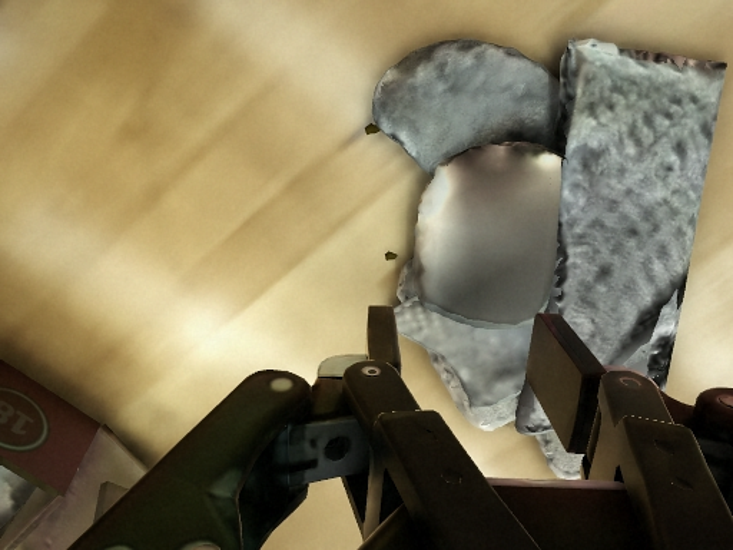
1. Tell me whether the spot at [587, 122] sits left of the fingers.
No.
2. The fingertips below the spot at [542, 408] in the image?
No.
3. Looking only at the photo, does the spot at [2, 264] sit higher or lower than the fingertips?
Higher.
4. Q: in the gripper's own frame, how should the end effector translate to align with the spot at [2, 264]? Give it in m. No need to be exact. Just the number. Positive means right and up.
[-0.17, 0.00]
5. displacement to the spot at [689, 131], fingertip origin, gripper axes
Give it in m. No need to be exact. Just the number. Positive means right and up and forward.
[0.08, 0.05, 0.05]
